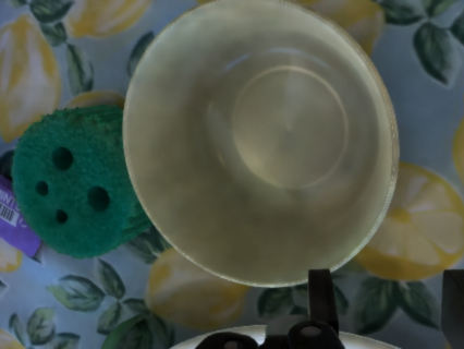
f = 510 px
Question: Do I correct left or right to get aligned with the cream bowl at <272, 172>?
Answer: left

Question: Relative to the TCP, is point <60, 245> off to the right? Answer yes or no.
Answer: no

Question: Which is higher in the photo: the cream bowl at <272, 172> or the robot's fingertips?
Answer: the cream bowl at <272, 172>

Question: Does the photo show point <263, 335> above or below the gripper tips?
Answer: below

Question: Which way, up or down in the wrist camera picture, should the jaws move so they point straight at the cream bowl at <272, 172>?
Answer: up

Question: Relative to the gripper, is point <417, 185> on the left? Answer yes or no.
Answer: no

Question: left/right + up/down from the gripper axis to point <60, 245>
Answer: left 7.2 inches and down 1.7 inches

